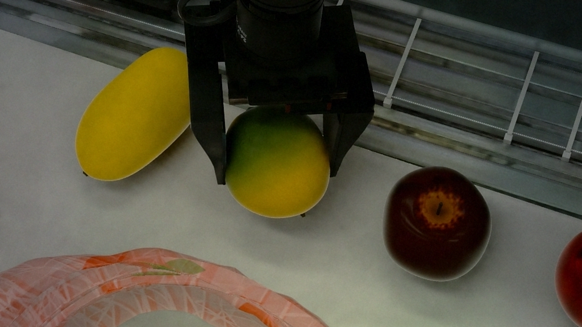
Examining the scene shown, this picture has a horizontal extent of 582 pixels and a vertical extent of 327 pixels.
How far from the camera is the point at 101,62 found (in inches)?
36.77

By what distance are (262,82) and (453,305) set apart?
22.3cm

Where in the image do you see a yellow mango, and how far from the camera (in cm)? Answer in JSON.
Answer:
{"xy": [156, 83], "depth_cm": 84.2}

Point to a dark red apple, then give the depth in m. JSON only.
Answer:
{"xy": [419, 219], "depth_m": 0.761}

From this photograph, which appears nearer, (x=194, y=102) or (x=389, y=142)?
(x=194, y=102)

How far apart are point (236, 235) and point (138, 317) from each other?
0.097m

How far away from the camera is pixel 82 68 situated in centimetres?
93.3

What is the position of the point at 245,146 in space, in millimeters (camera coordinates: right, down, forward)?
(-32, -12, 780)

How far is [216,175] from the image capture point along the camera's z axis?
0.799 m

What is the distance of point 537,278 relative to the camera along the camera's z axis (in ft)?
2.692

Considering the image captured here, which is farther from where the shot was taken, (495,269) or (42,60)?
(42,60)

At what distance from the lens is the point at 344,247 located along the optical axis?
33.24 inches

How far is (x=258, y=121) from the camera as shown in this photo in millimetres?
786

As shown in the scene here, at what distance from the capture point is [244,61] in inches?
29.51

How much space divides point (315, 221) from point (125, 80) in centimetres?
18.0

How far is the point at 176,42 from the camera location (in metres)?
0.961

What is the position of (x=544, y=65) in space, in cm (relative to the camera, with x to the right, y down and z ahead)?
(20.5, -8.0, 90.0)

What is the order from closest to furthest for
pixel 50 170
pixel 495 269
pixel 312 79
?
1. pixel 312 79
2. pixel 495 269
3. pixel 50 170

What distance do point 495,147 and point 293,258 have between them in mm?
187
